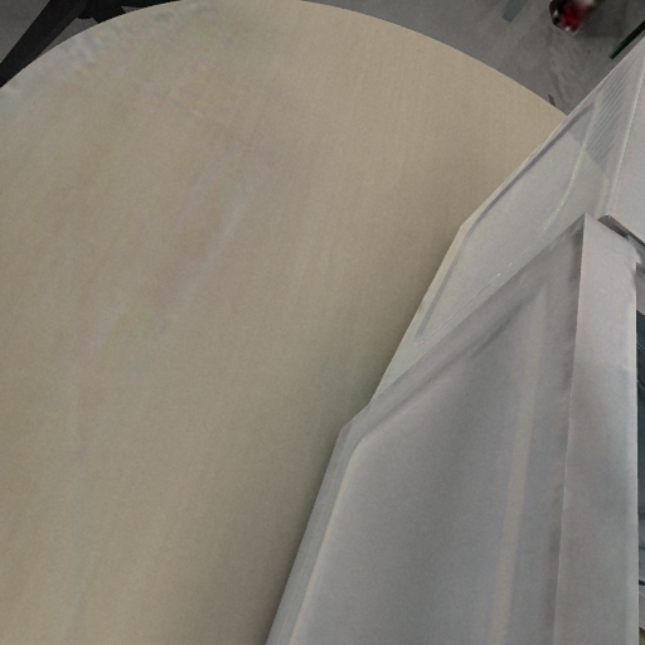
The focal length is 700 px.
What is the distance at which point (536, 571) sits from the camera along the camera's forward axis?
213 millimetres

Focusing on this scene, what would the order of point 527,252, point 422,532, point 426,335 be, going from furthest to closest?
point 426,335 → point 527,252 → point 422,532

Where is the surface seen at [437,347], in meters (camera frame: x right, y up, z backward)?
(0.066, -0.014, -0.405)

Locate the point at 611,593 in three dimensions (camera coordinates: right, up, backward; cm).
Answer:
(8.6, -8.0, -20.8)

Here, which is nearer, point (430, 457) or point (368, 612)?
point (368, 612)

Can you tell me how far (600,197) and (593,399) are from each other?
14.0 centimetres

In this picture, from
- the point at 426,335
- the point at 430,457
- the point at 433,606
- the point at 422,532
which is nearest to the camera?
the point at 433,606

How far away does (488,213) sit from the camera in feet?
2.02

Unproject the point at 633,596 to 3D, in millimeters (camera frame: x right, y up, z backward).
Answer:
(93, -82, -211)

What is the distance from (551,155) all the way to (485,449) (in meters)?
0.33

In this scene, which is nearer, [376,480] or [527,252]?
[376,480]

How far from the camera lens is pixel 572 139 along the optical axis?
51.4 cm

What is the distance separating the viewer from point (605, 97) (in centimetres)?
49.8

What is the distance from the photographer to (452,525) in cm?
27.4

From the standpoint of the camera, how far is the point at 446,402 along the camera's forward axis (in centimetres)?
34.8

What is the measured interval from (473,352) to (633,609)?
16.1 centimetres

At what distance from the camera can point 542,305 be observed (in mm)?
309

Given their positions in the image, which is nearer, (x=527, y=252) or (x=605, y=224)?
(x=605, y=224)

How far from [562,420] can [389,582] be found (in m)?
0.11

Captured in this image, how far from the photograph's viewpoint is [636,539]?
22.5 cm

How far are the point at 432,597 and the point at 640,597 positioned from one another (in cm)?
31.8

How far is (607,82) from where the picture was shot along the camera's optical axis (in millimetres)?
525

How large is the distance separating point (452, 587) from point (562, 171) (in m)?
0.32
